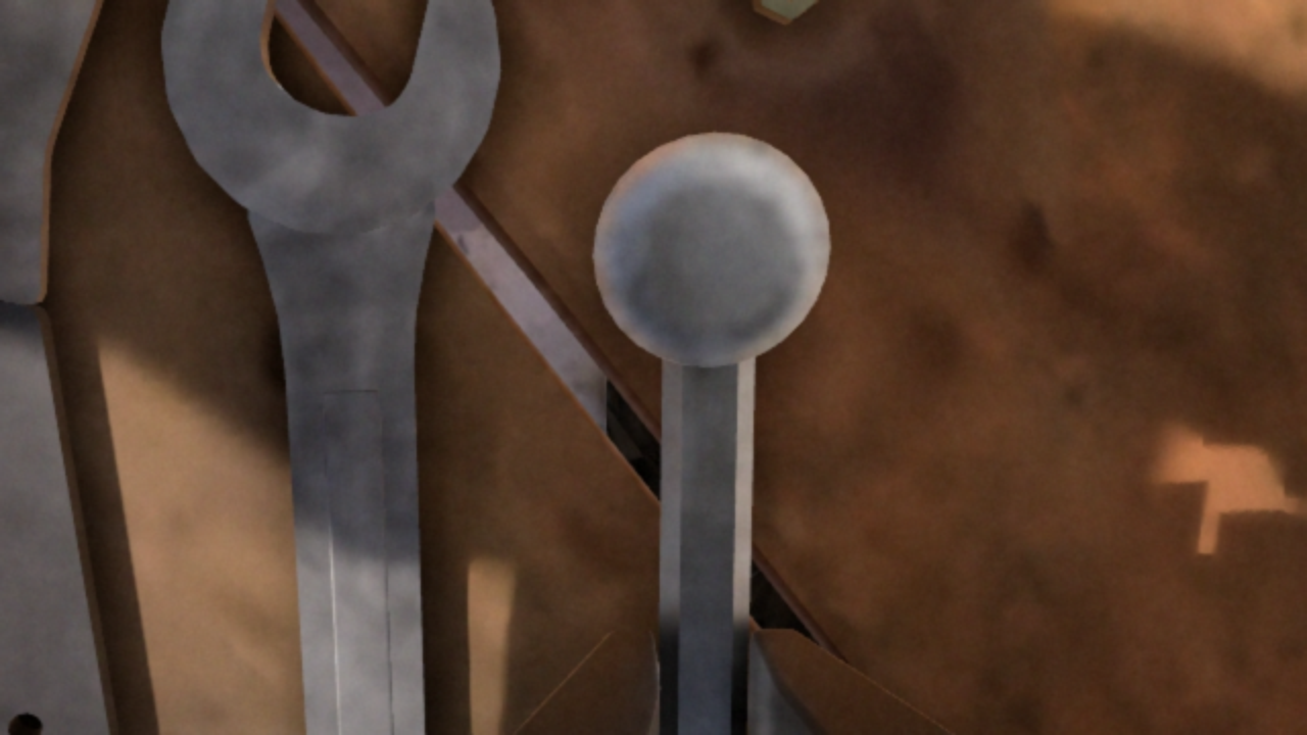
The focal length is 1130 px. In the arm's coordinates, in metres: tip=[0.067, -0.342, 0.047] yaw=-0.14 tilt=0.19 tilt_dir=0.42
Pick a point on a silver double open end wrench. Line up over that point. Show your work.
Silver double open end wrench: pixel (356, 540)
Going straight down, the gripper lands at: (637, 586)
Offset right in the image ≈ -0.033 m
Offset up in the image ≈ 0.009 m
Image right, in the arm's axes = (cos(yaw), sin(yaw)) = (cos(-0.14), sin(-0.14)) = (0.990, -0.140)
Image up, in the arm's axes = (-sin(yaw), cos(yaw)) = (0.140, 0.990)
Move = offset right × image right + offset up × image up = -0.033 × (0.990, -0.140) + 0.009 × (0.140, 0.990) = (-0.031, 0.014) m
Goal = tip + move = (0.067, -0.342) + (-0.031, 0.014) = (0.036, -0.328) m
Length of the move = √((-0.031)² + 0.014²) = 0.034 m
Lined up already (within 0.02 m)? 0.034 ≥ 0.02, so no
